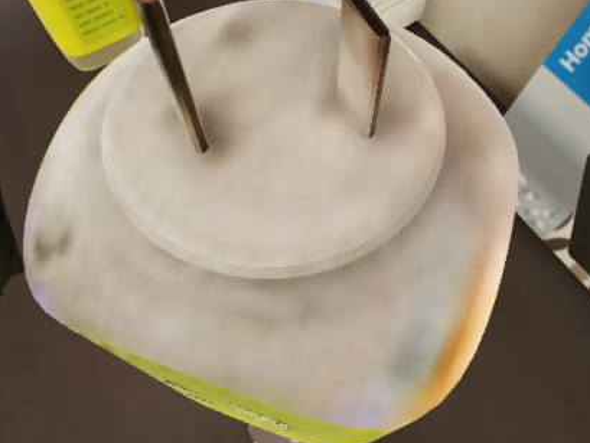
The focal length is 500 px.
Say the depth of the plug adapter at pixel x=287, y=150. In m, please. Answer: Close to 0.050 m.
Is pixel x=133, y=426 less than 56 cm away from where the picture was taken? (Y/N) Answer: Y.
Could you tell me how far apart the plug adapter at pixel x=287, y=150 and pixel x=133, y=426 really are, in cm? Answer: 22.4 cm
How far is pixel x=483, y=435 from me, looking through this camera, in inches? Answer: I'd say 8.9 in.
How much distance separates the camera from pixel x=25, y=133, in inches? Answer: The camera is 12.3 in from pixel x=25, y=133.
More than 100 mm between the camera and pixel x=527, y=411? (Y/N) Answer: Y.
